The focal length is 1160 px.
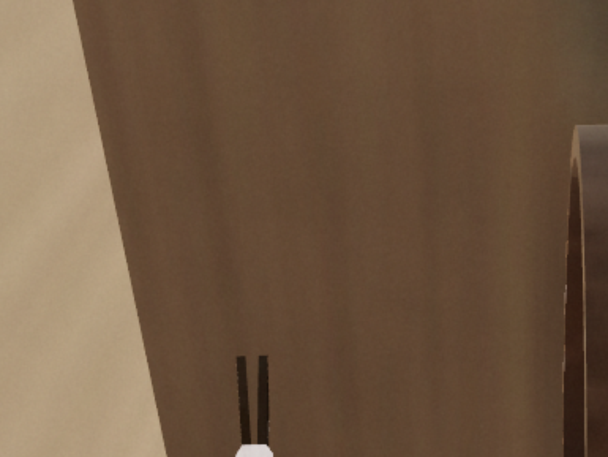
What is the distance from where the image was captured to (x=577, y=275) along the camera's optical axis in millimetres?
190

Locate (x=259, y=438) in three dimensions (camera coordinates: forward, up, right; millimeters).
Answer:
(119, -22, -5)

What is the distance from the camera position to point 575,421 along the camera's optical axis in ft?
0.66

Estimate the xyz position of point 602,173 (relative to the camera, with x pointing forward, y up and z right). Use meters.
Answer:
(0.127, 0.006, 0.032)

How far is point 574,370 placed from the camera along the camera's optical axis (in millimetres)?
199

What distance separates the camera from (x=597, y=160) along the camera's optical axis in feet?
0.43

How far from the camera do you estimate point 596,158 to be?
13.0 cm

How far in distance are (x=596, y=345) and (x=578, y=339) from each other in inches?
3.49

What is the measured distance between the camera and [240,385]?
12.3 centimetres

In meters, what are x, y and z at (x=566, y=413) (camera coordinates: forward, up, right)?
(0.201, -0.032, 0.045)

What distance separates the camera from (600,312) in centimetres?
11.2

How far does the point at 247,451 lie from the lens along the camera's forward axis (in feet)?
0.39

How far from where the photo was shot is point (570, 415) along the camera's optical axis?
0.659 feet
